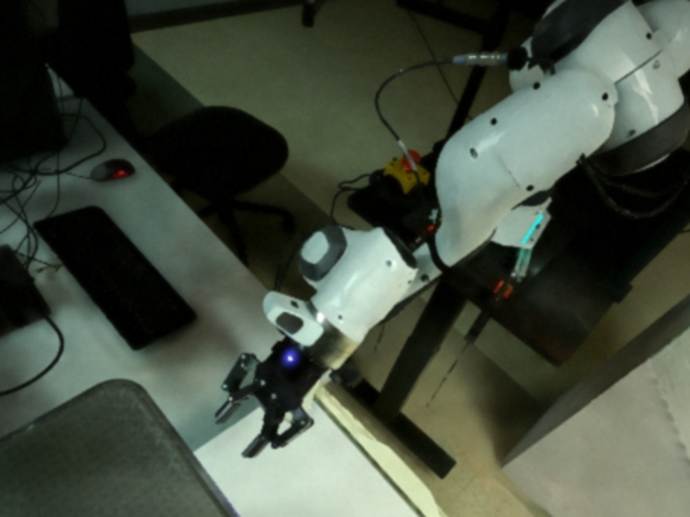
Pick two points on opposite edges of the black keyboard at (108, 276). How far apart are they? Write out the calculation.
True span ≈ 16.4 cm
Endpoints: (87, 294), (139, 251)
Apparent span = sqrt((139 - 87)^2 + (294 - 251)^2) = 67 px
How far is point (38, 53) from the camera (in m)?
1.124
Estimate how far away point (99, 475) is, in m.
0.358
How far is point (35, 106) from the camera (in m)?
1.197
